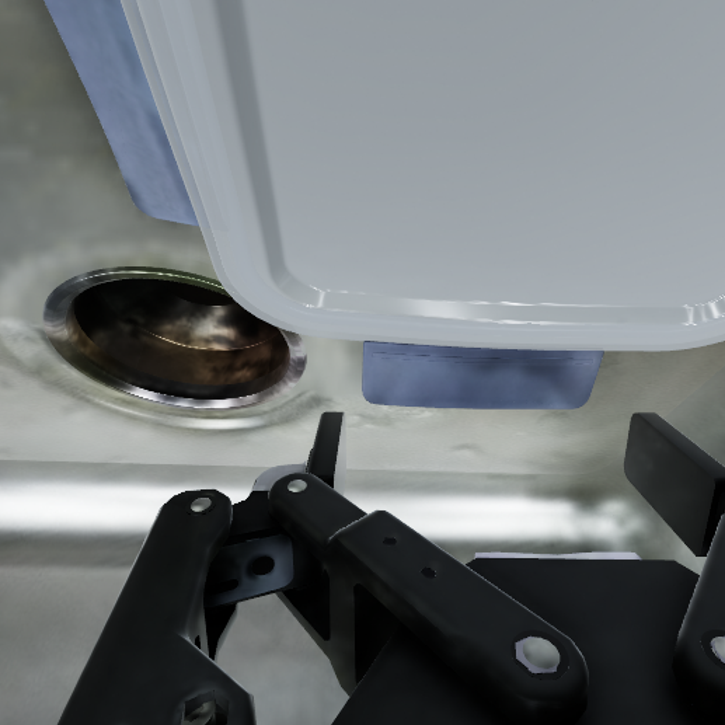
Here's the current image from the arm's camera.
how far is pixel x=699, y=408 from pixel x=637, y=546 in real life
Use centimetres. No need to be exact. Answer in JSON.
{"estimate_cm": 10}
Would you say pixel x=261, y=527 or pixel x=699, y=408 is farther from the camera? Answer in JSON.
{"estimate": "pixel x=699, y=408"}
Distance of pixel x=206, y=376 from the lens (centimetres)? No need to be exact. Answer in JSON.
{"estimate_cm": 23}
whether pixel x=126, y=429 is farther from the viewer than pixel x=544, y=661
Answer in JSON.
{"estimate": true}
From the camera, how far is pixel x=140, y=379 (centimetres)? No need to be exact. Answer in JSON.
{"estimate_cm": 22}
20 cm — is pixel x=637, y=546 closer than that to the camera? Answer in JSON.
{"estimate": false}
I want to know how far pixel x=544, y=661 is from pixel x=140, y=379. Use centimetres. No need to be exact. Answer in JSON.
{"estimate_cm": 20}
